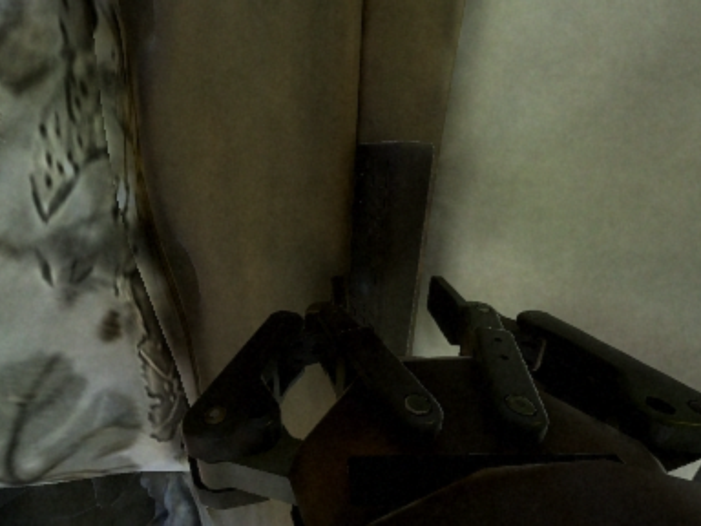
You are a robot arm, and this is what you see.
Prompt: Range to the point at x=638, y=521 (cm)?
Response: It's roughly 3.3 cm from the lens.

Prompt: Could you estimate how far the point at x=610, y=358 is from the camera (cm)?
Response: Maybe 9.8 cm.

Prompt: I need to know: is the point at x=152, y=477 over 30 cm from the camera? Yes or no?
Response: yes

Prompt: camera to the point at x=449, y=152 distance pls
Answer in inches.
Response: 8.5 in, roughly.

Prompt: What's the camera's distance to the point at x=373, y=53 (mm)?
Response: Somewhere near 173 mm.

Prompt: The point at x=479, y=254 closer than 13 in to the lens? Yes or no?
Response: yes

